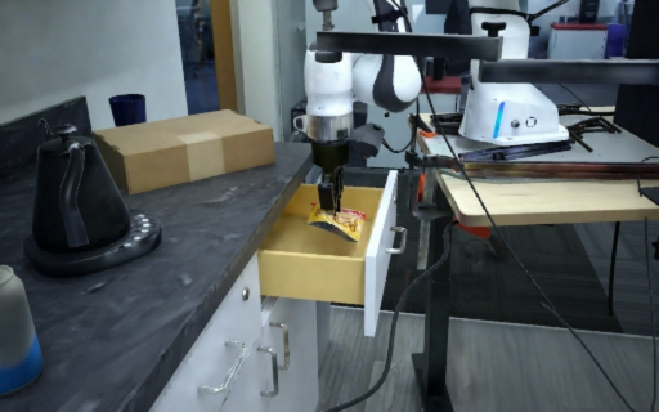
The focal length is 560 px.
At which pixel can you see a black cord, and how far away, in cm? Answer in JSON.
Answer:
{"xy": [440, 262], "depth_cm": 94.3}

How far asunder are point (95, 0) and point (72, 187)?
3.179 feet

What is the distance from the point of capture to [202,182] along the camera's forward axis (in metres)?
1.133

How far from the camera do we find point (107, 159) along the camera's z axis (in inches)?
45.09

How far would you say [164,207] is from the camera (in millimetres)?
1015

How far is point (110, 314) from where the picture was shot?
27.74 inches

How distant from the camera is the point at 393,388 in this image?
1823 millimetres

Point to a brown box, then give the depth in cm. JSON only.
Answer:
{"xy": [211, 152], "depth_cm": 114.2}

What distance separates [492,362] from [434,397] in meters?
0.375

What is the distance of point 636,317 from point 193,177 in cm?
184.2

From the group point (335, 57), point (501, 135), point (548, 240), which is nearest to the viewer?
point (335, 57)

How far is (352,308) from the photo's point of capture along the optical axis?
2.243 meters

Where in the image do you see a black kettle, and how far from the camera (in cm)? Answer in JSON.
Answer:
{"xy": [70, 219], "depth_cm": 70.6}

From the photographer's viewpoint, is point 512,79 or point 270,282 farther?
point 270,282

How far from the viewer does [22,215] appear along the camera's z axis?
3.253 ft

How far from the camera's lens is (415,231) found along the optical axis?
2.887 metres

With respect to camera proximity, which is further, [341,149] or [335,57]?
[341,149]

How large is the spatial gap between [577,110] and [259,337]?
0.978 metres

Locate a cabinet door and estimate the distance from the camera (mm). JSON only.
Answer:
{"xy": [254, 377], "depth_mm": 1008}

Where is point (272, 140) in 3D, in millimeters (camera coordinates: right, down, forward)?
(-123, -140, 1217)

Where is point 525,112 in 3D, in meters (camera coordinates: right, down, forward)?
(0.398, -0.189, 1.146)
